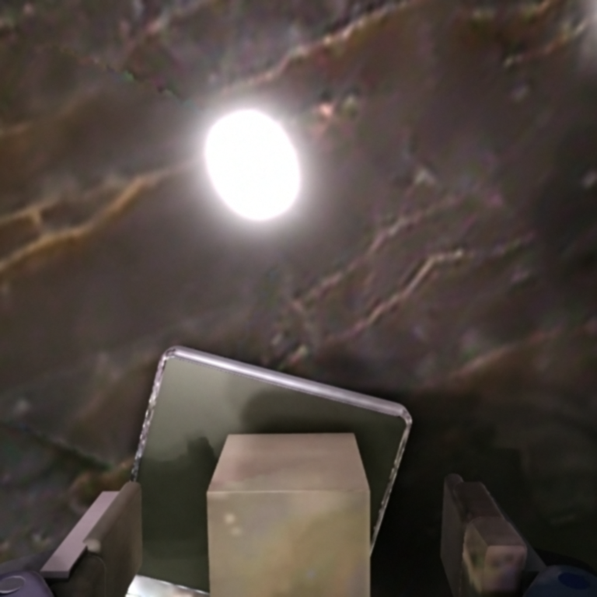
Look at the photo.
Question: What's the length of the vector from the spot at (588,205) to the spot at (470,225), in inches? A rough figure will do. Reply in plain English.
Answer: Close to 2 inches.

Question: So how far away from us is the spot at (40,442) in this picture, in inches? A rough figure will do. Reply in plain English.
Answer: Its depth is about 9 inches.

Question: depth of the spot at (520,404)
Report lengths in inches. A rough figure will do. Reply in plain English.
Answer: It's about 9 inches away.

